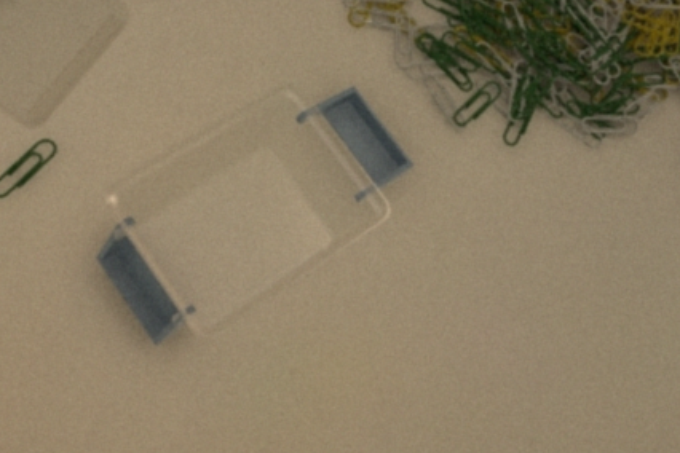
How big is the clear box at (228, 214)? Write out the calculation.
Real size ≈ 11.2 cm
Opposite edges: (118, 290), (376, 115)
Size in pixels = √((376 − 118)² + (290 − 115)²) = 312 px
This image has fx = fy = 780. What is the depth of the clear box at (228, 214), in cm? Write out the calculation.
Depth = focal length × real size / size in pixels = 780 × 11.2 / 312 = 28.0 cm
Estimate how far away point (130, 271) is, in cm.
26.9
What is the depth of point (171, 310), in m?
0.261
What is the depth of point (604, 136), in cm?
34.0
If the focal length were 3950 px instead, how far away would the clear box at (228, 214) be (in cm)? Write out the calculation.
Depth = focal length × real size / size in pixels = 3950 × 11.2 / 312 = 141.8 cm
